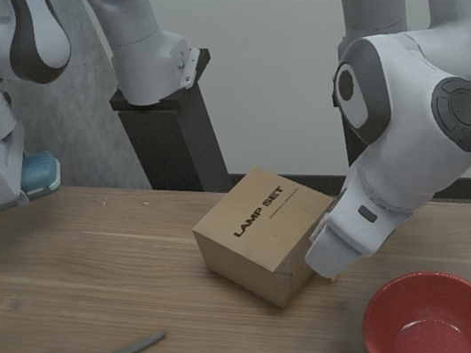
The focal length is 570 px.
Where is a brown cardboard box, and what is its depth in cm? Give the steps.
Position in the image: (271, 236)
Edge pixels: (235, 282), (291, 180)
Apparent size = √((291 - 235)² + (282 - 180)²) = 116 px
Actual size ≈ 17.0 cm
Depth = focal length · actual size / apparent size = 570 · 17.0 / 116 = 83.5 cm
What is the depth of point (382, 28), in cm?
99.1
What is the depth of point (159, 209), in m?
1.000
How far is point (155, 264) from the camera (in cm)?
90.5
